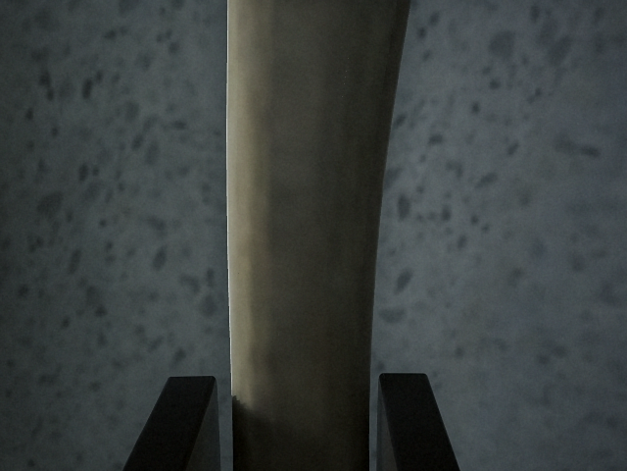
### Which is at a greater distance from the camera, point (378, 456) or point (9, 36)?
Point (9, 36).

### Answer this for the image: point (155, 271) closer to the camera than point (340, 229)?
No.

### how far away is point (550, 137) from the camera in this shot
Roughly 5.9 inches.

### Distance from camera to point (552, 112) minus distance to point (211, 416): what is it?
Roughly 1.8 inches.

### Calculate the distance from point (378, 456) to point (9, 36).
Roughly 4.2 inches.

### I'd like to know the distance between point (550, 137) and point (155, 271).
Roughly 3.4 inches.

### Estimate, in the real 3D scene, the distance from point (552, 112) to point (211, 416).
Roughly 3.6 inches.

